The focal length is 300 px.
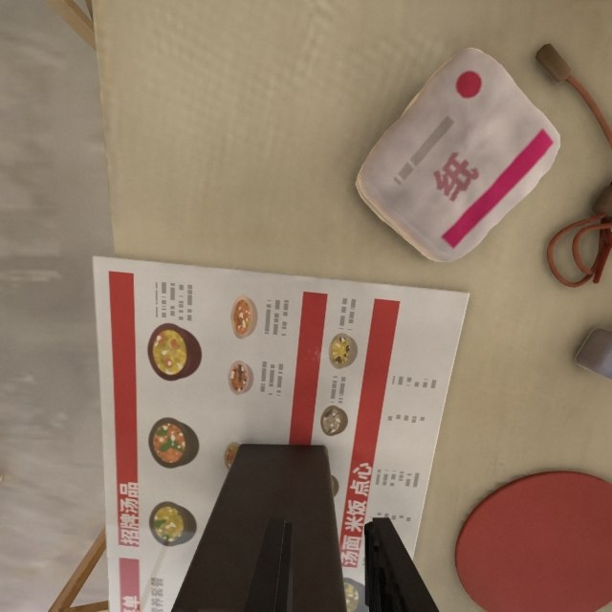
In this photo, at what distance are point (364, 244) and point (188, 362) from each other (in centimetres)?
17.7

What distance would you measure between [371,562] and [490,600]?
1.062ft

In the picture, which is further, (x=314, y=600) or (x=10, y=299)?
(x=10, y=299)

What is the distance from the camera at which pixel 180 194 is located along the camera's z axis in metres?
0.234

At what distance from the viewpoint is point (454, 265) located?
0.241 m

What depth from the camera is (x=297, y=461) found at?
24.9cm

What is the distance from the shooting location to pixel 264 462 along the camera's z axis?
247 millimetres

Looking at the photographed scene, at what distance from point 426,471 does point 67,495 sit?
4.877 ft

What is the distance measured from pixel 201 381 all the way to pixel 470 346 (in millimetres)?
231

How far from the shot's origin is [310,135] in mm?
224

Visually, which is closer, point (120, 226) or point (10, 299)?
point (120, 226)

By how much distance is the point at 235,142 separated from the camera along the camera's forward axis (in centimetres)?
22.6

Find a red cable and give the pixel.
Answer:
(601,204)

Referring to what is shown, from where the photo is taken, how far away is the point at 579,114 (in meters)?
0.219

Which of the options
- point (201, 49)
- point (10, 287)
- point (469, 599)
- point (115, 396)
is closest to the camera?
point (201, 49)

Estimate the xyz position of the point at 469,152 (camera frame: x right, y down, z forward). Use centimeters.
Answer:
(9.8, -9.2, 18.3)

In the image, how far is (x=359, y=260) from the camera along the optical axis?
9.52 inches

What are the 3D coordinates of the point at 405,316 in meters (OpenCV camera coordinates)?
(0.081, 0.009, 0.247)
